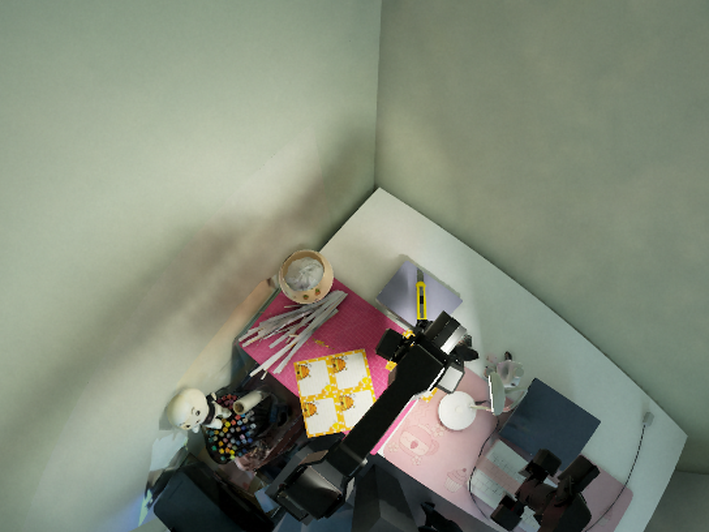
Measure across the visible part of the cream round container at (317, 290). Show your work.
True size: about 13.4 cm
Edges: (278, 277), (333, 277)
Size in the image = 333 - 278 = 55 px
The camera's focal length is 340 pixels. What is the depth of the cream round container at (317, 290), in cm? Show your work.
Distance = focal length * true size / size in the image = 340 * 13.4 / 55 = 82.8 cm
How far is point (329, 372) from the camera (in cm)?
83.5
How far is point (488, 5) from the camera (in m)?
0.339
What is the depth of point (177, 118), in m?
0.315
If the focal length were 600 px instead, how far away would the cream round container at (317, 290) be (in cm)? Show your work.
Distance = focal length * true size / size in the image = 600 * 13.4 / 55 = 146.2 cm
